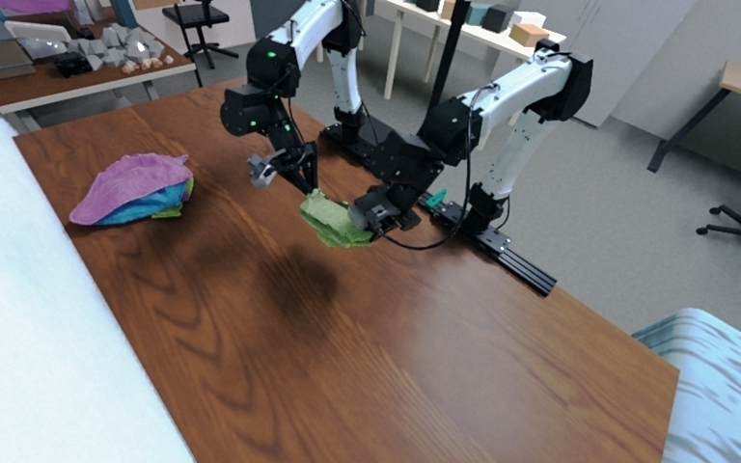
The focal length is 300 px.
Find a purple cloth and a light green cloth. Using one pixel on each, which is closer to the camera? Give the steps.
Purple cloth: pixel (117, 185), depth ≈ 72.4 cm
Light green cloth: pixel (317, 210), depth ≈ 59.9 cm
Compare the depths: 59.9 < 72.4
Closer to the camera: light green cloth
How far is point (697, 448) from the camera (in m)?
0.615
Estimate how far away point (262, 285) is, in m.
0.690
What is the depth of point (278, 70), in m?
0.507
